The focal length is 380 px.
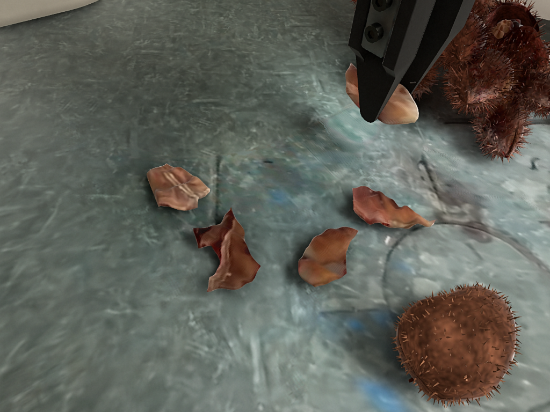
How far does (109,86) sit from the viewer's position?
204 mm

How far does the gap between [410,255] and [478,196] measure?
0.165 ft

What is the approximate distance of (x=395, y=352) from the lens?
129mm

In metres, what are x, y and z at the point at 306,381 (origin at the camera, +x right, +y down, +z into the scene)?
(0.010, 0.057, 0.122)

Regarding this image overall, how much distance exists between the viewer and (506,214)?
0.168 meters

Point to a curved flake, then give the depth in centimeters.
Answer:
(323, 268), 14.0 centimeters

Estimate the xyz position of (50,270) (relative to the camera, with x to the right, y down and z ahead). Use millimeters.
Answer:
(-84, 24, 140)

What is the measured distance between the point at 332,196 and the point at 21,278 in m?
0.126

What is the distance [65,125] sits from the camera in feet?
0.607

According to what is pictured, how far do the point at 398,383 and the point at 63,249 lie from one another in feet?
0.431

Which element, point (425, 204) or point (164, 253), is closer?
point (164, 253)

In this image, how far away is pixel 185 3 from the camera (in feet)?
0.857

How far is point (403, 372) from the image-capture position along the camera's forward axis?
0.126m

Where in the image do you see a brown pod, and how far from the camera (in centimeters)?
(438, 334), 10.8 centimeters

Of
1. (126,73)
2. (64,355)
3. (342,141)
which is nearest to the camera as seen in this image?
(64,355)

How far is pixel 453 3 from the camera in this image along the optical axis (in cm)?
13.2

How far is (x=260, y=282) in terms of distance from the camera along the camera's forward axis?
14.2cm

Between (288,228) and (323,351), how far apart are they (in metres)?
0.051

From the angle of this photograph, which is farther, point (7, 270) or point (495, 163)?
point (495, 163)
